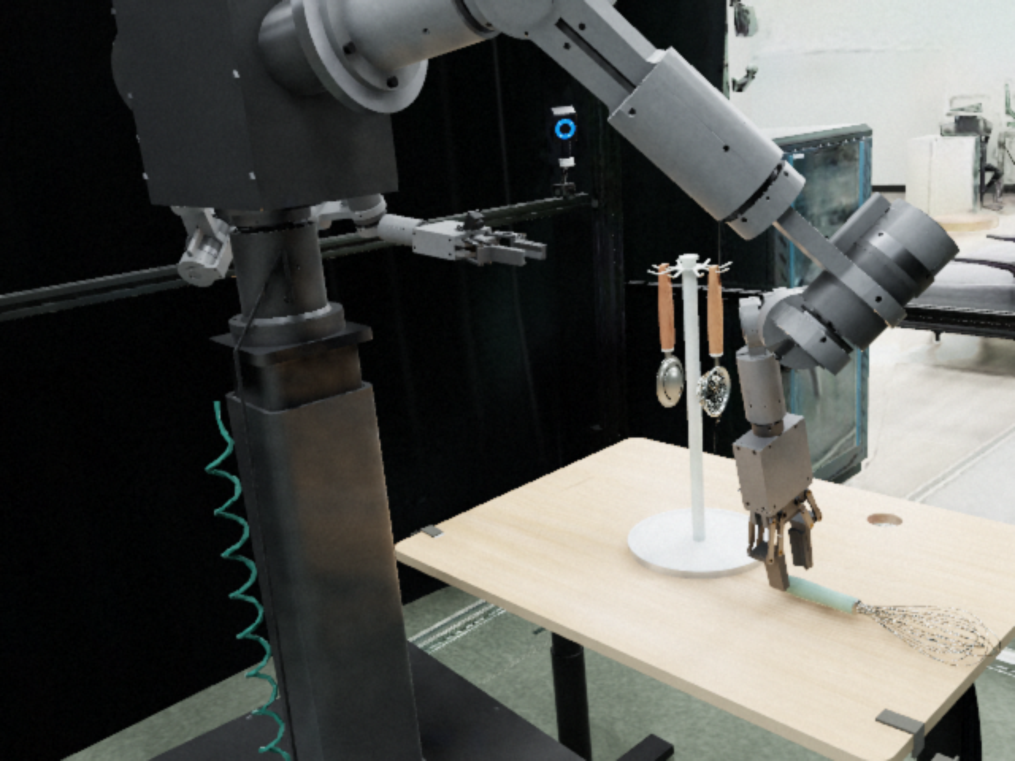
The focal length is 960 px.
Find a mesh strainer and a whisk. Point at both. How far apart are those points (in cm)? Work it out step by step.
Mesh strainer: pixel (716, 336), depth ≈ 127.8 cm
Whisk: pixel (804, 588), depth ≈ 121.7 cm
Gap across the image ≈ 33.7 cm
Depth gap = 127.8 - 121.7 = 6.1 cm
Distance = √(gap across the image² + depth gap²) = √(33.7² + 6.1²) = 34.2 cm
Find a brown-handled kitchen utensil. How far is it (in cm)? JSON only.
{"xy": [666, 298], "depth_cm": 131.2}
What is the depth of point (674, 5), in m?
2.396
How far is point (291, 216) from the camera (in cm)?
108.7
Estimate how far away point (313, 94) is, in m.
0.957
